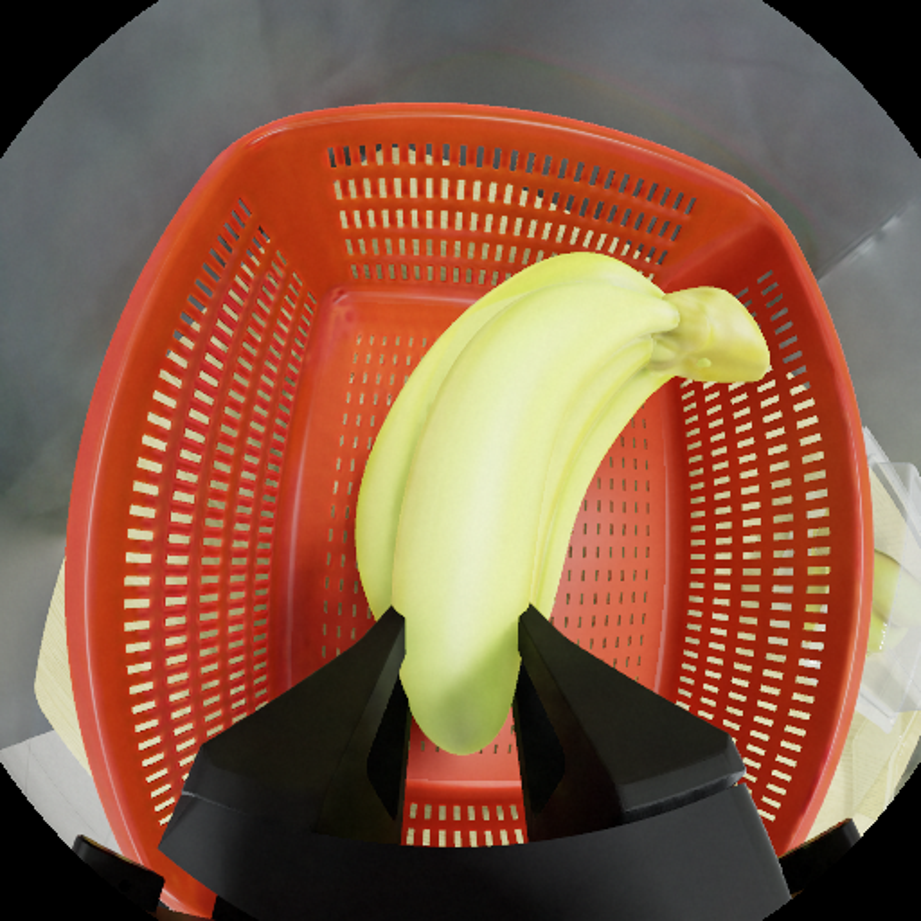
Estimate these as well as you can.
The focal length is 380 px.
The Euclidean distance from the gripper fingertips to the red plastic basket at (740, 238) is 8.2 in.
